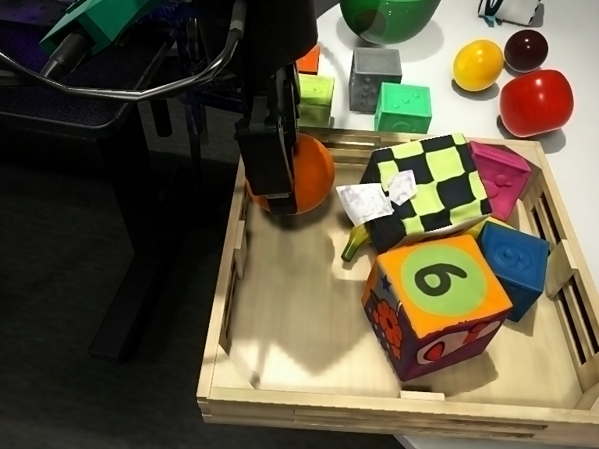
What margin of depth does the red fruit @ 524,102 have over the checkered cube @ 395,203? 6.7 inches
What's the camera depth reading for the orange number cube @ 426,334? 13.0 inches
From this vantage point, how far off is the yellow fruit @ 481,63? 23.5 inches
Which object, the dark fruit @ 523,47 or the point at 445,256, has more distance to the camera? The dark fruit @ 523,47
